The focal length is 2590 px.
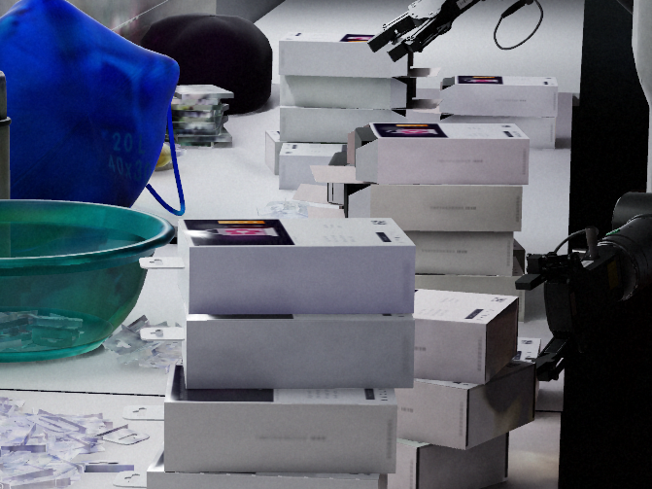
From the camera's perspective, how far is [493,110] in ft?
13.343

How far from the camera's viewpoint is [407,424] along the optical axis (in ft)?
6.859

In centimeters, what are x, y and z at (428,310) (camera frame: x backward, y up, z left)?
(-211.0, -5.4, -8.4)

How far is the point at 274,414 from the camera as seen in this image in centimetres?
179.5

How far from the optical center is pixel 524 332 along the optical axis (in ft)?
8.967

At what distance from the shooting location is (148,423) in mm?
2332

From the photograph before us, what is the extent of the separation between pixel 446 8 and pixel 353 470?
1284 millimetres

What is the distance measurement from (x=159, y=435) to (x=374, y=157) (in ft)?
1.828

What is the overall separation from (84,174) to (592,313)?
40.54 inches

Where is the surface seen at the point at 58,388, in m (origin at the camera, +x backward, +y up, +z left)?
(-2.457, -0.136, 0.253)

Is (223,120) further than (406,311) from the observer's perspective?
Yes

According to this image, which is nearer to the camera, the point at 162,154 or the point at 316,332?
the point at 316,332

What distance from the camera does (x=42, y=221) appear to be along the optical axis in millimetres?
2784

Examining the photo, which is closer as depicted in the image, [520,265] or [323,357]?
[323,357]

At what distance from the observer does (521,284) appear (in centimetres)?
218.2

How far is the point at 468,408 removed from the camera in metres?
2.062

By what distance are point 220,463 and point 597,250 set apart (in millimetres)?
593

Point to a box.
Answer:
(298, 343)
